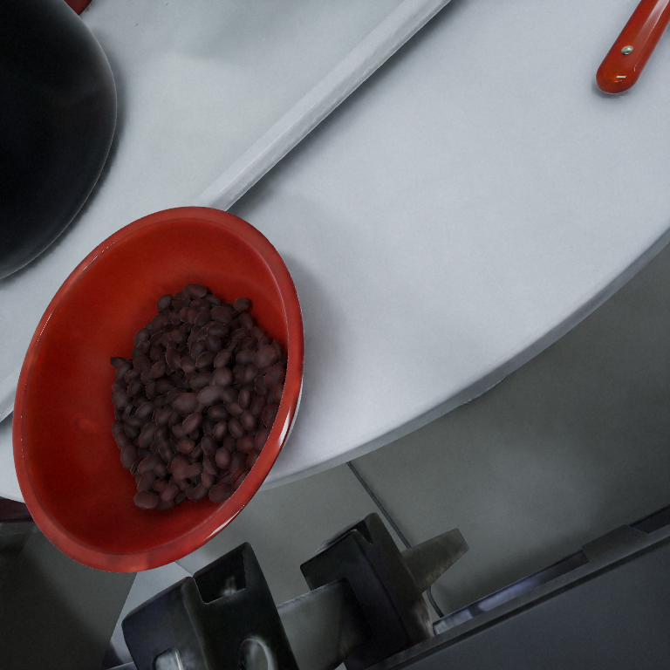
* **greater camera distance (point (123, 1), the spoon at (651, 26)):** Point (123, 1)
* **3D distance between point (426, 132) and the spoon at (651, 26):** 11 cm
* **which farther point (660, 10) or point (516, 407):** Point (516, 407)
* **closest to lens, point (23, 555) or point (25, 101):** Point (25, 101)
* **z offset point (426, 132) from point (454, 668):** 16 cm
